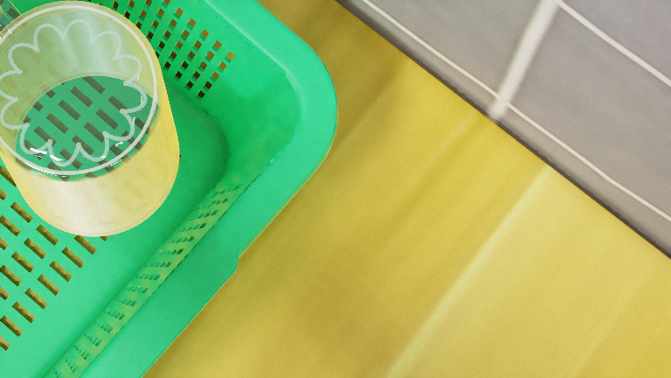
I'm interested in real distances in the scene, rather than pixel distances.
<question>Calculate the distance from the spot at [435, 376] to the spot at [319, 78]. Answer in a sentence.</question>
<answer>The spot at [435, 376] and the spot at [319, 78] sit about 16.2 centimeters from each other.</answer>
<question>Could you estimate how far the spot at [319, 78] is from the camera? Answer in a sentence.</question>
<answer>The camera is separated from the spot at [319, 78] by 81.2 centimeters.</answer>
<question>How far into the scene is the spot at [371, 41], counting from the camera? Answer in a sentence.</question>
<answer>The camera depth at the spot at [371, 41] is 91.9 centimeters.</answer>
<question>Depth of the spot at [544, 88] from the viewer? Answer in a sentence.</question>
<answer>The depth of the spot at [544, 88] is 79.9 centimeters.</answer>
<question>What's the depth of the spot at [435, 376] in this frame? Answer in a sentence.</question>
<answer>In this image, the depth of the spot at [435, 376] is roughly 89.3 centimeters.</answer>
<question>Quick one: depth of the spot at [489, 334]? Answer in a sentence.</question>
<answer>Along the camera's viewing axis, the spot at [489, 334] is 89.8 centimeters out.</answer>
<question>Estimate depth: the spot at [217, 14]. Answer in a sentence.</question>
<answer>The z-distance from the camera to the spot at [217, 14] is 81.6 centimeters.</answer>
